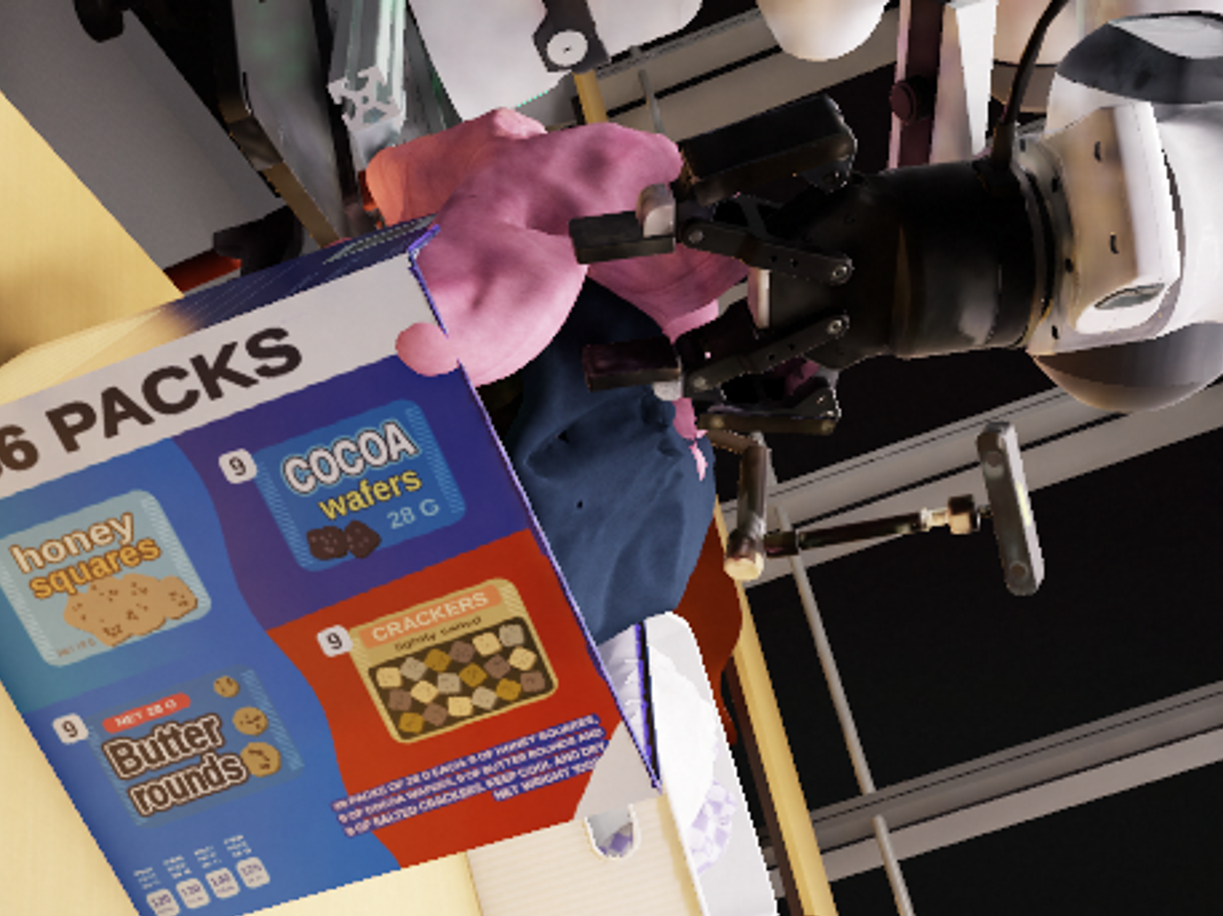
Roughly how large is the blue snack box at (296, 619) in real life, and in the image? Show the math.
Physical size ≈ 26.0 cm
Edge pixels: (139, 312), (421, 862)
Apparent size = √((421 − 139)² + (862 − 312)²) = 618 px
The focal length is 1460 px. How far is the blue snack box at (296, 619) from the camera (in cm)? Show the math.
Depth = focal length × physical size ÷ apparent size = 1460 × 26.0 ÷ 618 = 61.4 cm
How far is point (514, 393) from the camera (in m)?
0.66
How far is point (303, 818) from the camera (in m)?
0.62
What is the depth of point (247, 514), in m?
0.56
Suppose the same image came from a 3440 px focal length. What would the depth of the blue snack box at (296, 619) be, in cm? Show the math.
Depth = focal length × physical size ÷ apparent size = 3440 × 26.0 ÷ 618 = 144.7 cm
